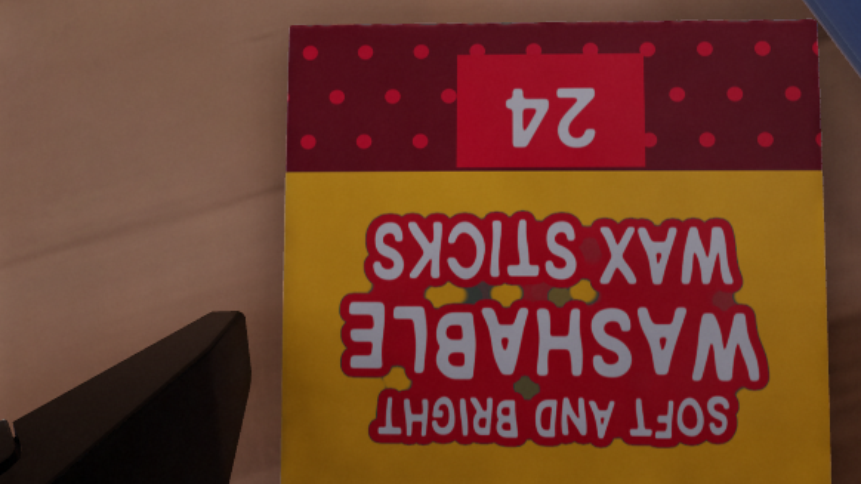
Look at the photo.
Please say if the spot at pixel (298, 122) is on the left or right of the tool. left
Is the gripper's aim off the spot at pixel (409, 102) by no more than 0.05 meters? yes
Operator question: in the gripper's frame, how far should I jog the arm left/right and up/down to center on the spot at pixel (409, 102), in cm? left 1.9 centimeters and up 2.8 centimeters
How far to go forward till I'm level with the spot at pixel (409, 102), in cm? 1.5 centimeters
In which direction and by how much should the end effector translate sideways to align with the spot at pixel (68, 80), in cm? left 7.9 centimeters
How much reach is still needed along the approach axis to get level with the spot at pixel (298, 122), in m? 0.015 meters
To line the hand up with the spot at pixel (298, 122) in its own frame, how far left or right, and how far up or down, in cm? left 3.4 centimeters and up 2.5 centimeters
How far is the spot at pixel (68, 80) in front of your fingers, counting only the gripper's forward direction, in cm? 4.8 centimeters
